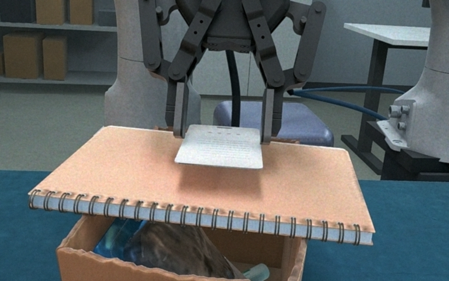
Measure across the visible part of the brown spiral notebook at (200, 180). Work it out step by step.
Actual span: about 21.4 cm
Edge pixels: (60, 165), (363, 198)
Span in the image = sqrt((363 - 60)^2 + (198 - 165)^2) = 305 px
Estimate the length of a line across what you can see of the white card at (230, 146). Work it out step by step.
Actual span: about 5.7 cm
Edge pixels: (182, 143), (261, 149)
Span in the image = sqrt((261 - 182)^2 + (149 - 143)^2) = 79 px
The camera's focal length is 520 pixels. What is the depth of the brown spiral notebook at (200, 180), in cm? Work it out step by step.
Depth = focal length * actual span / span in the image = 520 * 21.4 / 305 = 36.5 cm
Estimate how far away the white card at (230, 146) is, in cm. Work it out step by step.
Depth = focal length * actual span / span in the image = 520 * 5.7 / 79 = 37.5 cm
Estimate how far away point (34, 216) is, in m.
0.611
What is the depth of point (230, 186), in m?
0.354
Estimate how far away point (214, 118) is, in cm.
106.3
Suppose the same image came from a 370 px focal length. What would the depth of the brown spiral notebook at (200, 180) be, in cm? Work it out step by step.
Depth = focal length * actual span / span in the image = 370 * 21.4 / 305 = 26.0 cm
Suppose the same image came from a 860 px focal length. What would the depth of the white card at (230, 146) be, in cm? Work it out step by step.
Depth = focal length * actual span / span in the image = 860 * 5.7 / 79 = 62.1 cm
